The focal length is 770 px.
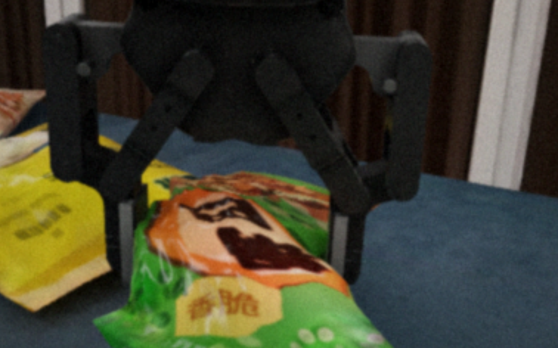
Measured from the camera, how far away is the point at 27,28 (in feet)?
3.661

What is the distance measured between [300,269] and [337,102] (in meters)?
0.704

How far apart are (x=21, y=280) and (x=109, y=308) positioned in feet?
0.163

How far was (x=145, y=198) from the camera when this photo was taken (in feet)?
1.021

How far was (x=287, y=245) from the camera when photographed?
29.3cm

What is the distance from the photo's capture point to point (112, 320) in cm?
27.5

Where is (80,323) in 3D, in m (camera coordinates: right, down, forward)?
(-0.106, 0.080, 0.412)

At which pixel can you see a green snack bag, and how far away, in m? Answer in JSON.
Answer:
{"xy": [192, 249], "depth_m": 0.281}

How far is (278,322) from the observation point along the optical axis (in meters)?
0.257

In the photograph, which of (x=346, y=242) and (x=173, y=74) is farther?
(x=346, y=242)

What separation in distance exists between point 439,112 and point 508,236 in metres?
0.400

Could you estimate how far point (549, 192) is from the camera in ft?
2.571

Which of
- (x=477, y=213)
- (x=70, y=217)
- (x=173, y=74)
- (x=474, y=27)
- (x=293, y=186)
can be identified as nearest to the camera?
(x=173, y=74)

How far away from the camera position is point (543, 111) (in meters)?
0.808

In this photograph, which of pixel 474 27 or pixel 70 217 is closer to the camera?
pixel 70 217

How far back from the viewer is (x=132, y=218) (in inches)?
11.67

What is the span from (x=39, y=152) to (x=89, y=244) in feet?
0.278

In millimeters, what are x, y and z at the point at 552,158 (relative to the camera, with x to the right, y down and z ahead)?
(276, -16, 778)
